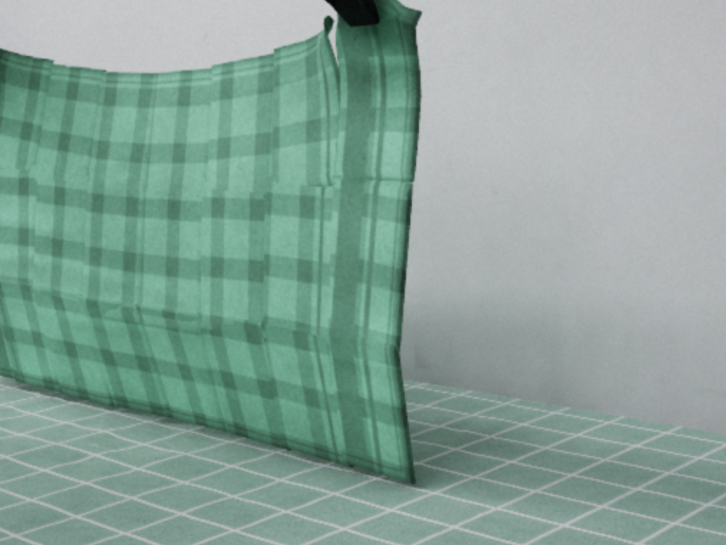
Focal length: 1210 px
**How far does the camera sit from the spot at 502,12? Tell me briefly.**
Maybe 91.2 centimeters.

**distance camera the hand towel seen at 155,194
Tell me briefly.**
Roughly 86.2 centimeters.

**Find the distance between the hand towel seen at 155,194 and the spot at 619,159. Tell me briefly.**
Close to 33.1 centimeters.

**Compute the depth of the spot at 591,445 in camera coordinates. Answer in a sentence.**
The spot at 591,445 sits about 80.9 centimeters away.

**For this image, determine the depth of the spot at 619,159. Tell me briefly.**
Looks like 85.9 centimeters.

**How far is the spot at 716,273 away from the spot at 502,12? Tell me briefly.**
25.9 centimeters or so.

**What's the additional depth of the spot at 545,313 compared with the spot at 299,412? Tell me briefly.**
Looks like 12.9 centimeters.

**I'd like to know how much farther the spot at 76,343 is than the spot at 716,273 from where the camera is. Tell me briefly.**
Just about 13.2 centimeters.

